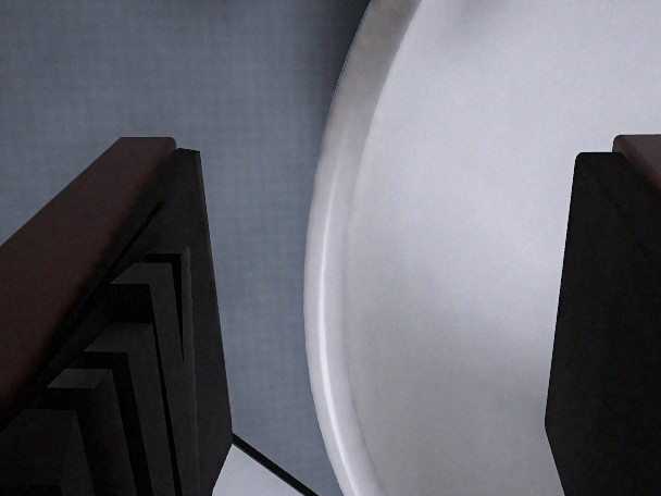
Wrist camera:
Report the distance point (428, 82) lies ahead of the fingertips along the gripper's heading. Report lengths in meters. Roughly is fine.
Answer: roughly 0.05 m
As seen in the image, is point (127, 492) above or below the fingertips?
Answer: below
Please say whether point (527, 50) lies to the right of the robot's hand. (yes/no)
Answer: yes
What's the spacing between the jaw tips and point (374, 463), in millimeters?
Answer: roughly 26 mm
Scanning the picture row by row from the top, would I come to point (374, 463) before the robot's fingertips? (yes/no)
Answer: no
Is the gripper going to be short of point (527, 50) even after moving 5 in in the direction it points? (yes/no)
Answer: no
